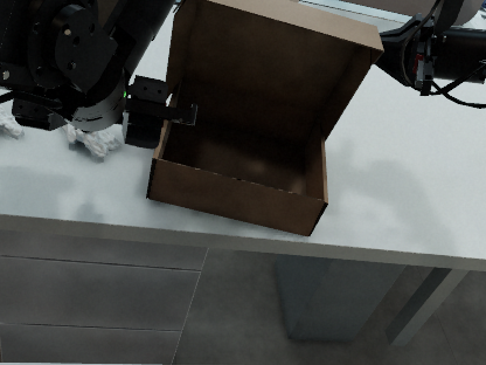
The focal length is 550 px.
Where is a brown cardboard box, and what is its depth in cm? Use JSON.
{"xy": [271, 100], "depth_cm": 75.0}
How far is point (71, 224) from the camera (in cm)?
59.7
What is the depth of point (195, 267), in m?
0.979
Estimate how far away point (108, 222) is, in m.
0.605
